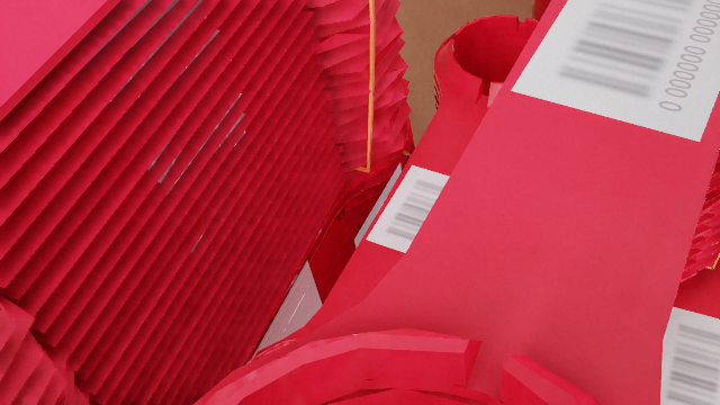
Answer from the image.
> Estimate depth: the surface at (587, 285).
6.1 centimeters
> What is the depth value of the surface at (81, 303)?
10.9 centimeters
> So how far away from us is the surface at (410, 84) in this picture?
40.9 centimeters
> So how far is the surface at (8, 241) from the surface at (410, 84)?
32.7 centimeters
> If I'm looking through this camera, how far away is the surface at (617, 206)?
6.6 centimeters
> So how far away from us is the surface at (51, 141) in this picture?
10.2 centimeters
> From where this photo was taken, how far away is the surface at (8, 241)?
9.5 centimeters
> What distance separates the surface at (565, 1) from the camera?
8.5 centimeters
